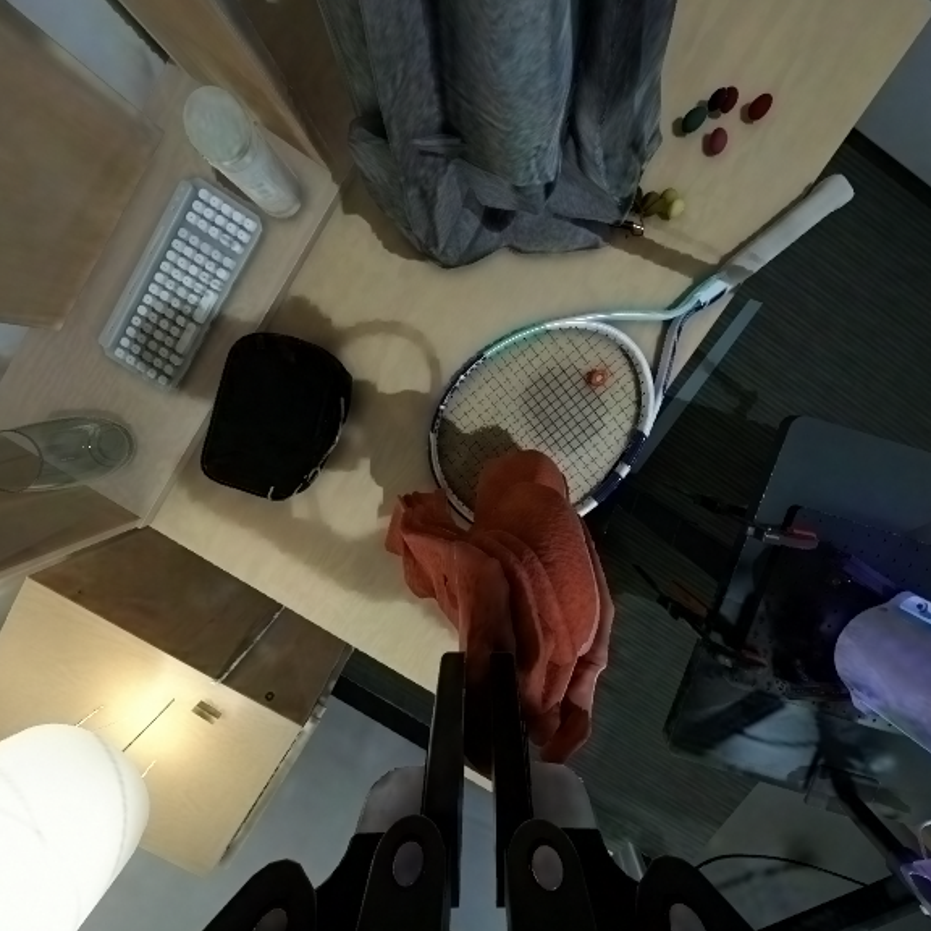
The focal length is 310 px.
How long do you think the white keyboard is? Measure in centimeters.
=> 28.2
